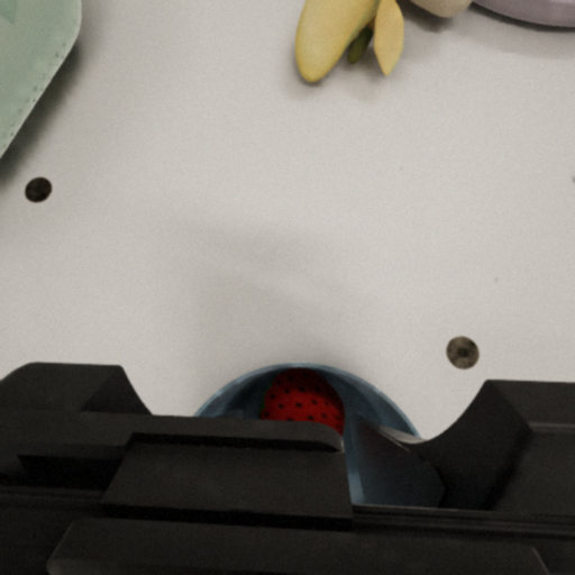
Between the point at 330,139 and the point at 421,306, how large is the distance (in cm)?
13.0

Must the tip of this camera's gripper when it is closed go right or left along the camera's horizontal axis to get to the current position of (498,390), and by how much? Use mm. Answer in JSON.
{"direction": "right", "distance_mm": 30}

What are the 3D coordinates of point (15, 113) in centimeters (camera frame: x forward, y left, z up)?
(18.3, 17.1, 10.9)

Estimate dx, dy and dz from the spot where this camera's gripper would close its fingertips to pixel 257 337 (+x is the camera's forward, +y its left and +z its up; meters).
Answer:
(0.029, 0.024, 0.038)

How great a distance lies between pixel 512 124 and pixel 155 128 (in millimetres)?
253

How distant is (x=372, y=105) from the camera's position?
0.209m

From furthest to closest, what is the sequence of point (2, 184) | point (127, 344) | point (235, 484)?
point (2, 184), point (127, 344), point (235, 484)

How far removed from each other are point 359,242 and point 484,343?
98 mm

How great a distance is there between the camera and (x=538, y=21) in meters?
0.210

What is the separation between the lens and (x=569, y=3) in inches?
7.54

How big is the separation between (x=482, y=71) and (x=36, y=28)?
0.956 ft

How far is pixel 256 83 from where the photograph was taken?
8.49 inches

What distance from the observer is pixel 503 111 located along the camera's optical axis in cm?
20.5

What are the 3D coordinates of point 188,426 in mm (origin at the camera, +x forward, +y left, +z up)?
(41, 14, -19)

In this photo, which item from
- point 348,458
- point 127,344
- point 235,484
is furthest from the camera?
point 127,344

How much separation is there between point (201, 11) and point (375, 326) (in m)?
0.273

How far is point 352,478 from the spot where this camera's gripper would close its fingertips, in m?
0.051

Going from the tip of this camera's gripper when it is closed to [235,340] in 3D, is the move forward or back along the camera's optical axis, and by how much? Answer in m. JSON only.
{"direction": "forward", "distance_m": 0.029}

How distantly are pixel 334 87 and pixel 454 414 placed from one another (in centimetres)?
23.4

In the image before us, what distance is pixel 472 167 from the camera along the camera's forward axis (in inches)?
7.82

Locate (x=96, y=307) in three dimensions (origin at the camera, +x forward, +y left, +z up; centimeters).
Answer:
(19.0, 12.5, -1.3)

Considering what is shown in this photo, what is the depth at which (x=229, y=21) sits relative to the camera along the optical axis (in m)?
0.226

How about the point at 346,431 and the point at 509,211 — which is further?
the point at 509,211

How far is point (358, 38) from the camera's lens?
0.202 m

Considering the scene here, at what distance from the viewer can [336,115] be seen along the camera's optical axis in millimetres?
209

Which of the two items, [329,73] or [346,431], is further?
[329,73]
